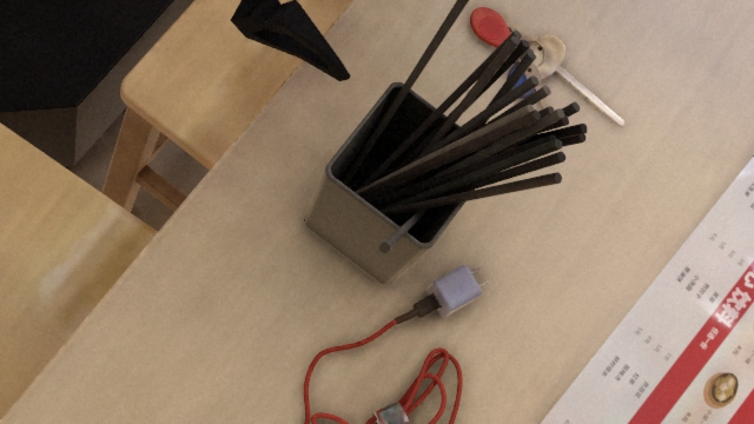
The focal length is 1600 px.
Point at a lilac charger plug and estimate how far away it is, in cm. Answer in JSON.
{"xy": [451, 291], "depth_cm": 118.4}
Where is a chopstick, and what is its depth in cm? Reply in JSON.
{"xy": [485, 116], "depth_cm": 107.4}
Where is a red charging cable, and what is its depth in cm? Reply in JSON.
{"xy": [397, 416], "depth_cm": 115.1}
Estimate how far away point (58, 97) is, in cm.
172.1
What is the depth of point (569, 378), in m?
1.213
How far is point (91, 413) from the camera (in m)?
1.135
